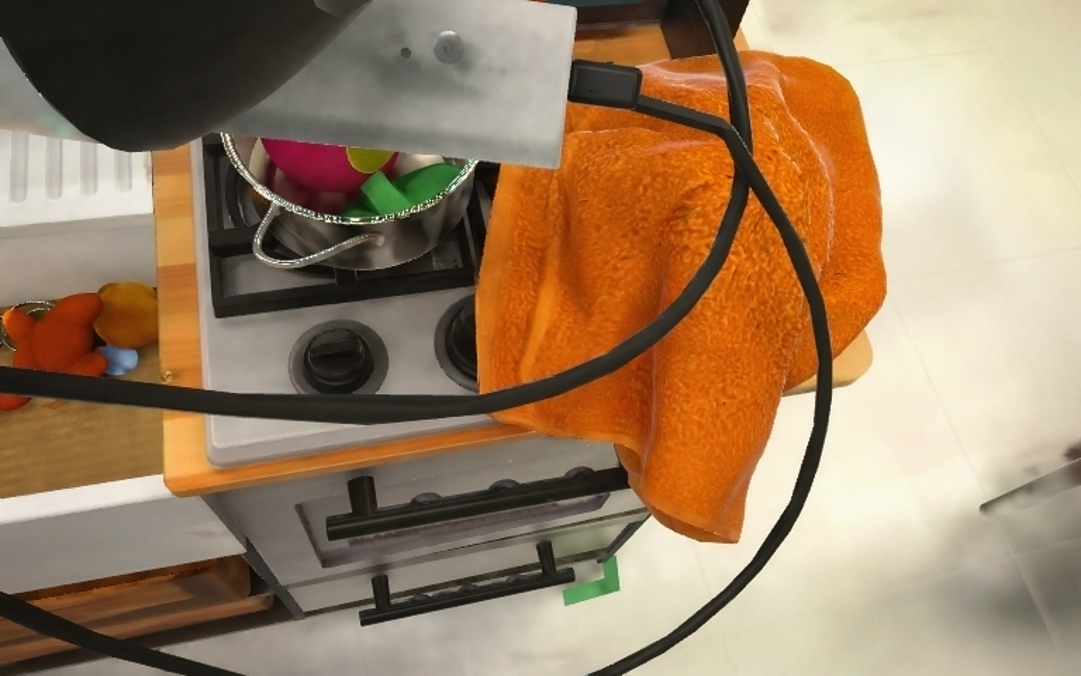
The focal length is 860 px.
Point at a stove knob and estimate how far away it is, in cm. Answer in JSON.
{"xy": [346, 354], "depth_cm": 42.5}
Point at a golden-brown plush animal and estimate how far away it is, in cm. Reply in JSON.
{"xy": [124, 320], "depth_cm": 51.8}
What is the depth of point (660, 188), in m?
0.37
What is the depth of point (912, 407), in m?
1.15
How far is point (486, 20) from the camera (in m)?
0.20
